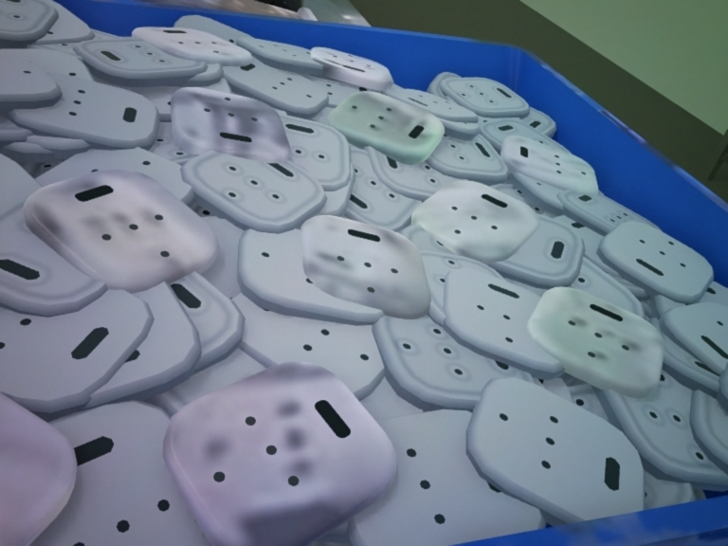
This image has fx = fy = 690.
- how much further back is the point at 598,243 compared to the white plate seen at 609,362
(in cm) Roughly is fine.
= 5
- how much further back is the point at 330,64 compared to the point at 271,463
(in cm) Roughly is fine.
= 14
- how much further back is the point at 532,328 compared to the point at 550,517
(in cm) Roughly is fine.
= 4
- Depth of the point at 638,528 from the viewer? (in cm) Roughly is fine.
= 11
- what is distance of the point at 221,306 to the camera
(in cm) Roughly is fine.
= 14
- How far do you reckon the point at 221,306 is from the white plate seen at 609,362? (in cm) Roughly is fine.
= 9
